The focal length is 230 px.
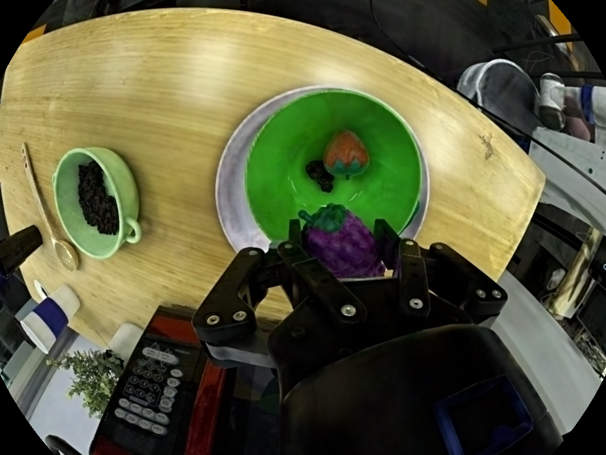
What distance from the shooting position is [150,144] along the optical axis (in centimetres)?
23.3

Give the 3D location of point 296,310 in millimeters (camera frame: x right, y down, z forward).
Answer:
(-2, 31, 84)

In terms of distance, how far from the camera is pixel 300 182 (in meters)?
0.255

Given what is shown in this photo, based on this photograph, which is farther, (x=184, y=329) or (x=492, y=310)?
(x=184, y=329)

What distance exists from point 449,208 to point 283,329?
0.298 meters

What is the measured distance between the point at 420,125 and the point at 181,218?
1.048ft

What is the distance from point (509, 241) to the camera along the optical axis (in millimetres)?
304

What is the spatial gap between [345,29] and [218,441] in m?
1.332

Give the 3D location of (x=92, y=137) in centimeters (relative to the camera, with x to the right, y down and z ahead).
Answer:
(-30.4, -13.0, 21.9)

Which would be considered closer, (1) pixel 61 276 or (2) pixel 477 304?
(2) pixel 477 304

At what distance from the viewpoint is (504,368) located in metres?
0.028

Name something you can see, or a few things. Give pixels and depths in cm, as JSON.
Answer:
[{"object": "light green bowl", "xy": [104, 247], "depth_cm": 25.4}, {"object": "white cup", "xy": [55, 313], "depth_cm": 26.0}, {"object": "potted green plant", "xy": [125, 346], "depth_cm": 30.8}, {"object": "beige spoon", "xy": [64, 250], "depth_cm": 28.7}]

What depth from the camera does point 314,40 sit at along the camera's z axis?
19.4 cm

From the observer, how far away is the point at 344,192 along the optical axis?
261mm

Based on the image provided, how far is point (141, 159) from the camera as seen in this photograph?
0.786 feet

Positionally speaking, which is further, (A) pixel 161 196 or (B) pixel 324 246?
(A) pixel 161 196

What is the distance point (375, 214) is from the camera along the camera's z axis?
241mm

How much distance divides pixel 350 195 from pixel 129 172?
282 millimetres
